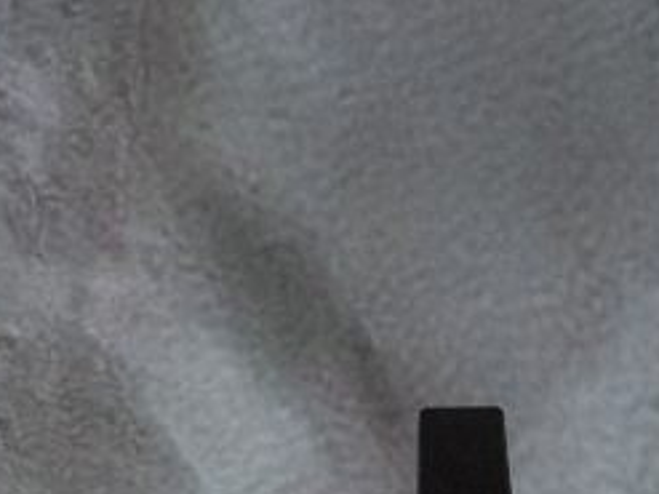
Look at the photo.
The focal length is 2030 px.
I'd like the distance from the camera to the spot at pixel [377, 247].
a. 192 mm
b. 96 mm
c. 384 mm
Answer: a.
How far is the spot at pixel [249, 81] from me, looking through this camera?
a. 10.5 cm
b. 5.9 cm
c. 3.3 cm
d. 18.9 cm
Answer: d.
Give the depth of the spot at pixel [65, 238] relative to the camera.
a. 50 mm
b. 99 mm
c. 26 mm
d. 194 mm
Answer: d.
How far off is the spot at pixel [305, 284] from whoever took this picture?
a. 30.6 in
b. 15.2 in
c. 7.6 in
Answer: c.
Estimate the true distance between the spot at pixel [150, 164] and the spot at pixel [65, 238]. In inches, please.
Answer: 0.4 in
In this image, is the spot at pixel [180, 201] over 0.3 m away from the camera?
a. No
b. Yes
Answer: a.
